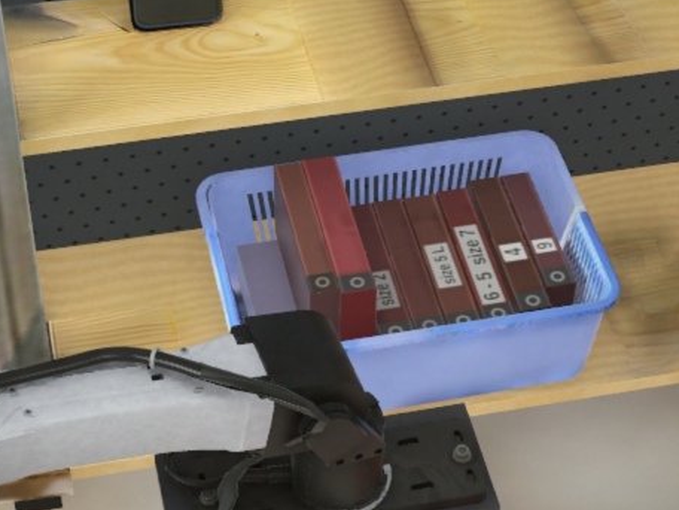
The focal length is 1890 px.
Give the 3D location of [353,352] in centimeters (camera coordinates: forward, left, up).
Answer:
(159.3, -1.2, -8.2)

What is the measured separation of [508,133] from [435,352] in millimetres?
262

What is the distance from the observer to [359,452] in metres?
1.21

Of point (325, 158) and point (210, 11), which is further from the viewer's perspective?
point (325, 158)

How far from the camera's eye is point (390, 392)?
1657mm

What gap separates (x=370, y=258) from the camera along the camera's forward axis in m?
1.71

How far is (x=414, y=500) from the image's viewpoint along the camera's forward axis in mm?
1277

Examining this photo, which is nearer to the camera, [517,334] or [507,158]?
[517,334]

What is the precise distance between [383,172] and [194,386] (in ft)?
2.11

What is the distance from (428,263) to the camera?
67.15 inches

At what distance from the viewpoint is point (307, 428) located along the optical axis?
3.860 feet

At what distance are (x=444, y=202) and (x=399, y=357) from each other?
202mm

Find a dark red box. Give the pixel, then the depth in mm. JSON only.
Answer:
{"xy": [559, 296], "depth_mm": 1697}

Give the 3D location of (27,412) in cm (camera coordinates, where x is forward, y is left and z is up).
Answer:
(112.2, 18.5, -9.3)

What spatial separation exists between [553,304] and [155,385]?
63.0 cm

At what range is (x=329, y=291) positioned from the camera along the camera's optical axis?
5.273ft

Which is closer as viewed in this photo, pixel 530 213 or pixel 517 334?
pixel 517 334

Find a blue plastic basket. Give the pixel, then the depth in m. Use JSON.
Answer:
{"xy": [548, 342], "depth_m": 1.654}

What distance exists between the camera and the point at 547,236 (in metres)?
1.73
